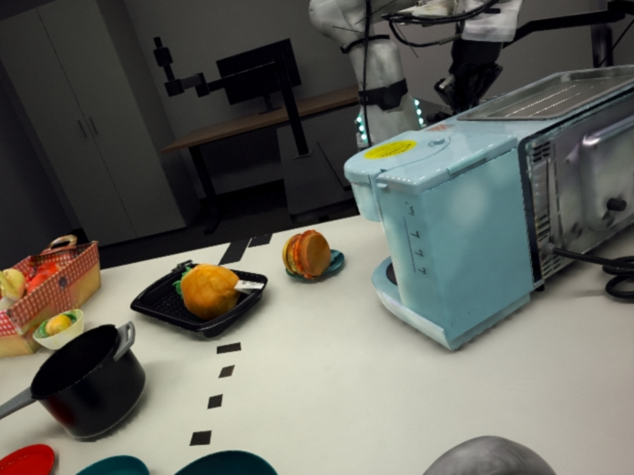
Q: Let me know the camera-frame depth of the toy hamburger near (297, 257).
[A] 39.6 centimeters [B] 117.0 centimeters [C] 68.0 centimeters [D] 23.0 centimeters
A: C
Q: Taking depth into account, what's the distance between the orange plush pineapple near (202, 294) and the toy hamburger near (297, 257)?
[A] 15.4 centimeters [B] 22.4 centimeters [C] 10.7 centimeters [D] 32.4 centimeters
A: A
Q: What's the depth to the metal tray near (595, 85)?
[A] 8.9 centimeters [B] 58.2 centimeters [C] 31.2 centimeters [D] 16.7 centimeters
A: B
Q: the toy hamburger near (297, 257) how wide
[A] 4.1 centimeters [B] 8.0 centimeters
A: B
